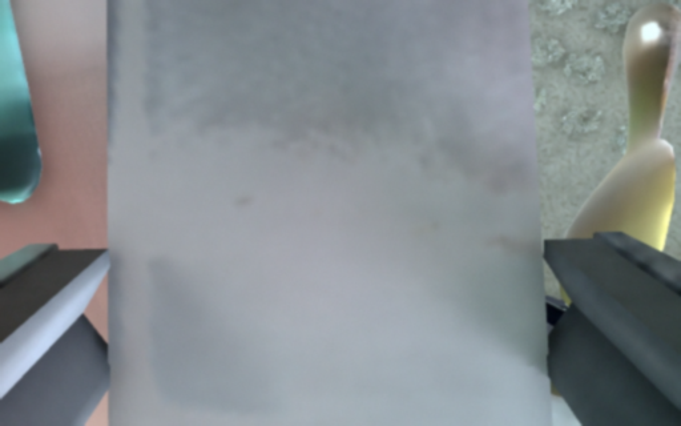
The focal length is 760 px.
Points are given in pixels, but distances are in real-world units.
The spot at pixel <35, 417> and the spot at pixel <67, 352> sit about 1.5 centimeters from each other.
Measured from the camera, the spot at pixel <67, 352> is 10.1 centimeters away.
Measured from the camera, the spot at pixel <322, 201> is 11.2 centimeters away.
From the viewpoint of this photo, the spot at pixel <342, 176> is 11.2 centimeters away.
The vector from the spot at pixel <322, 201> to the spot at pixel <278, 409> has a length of 3.1 centimeters.
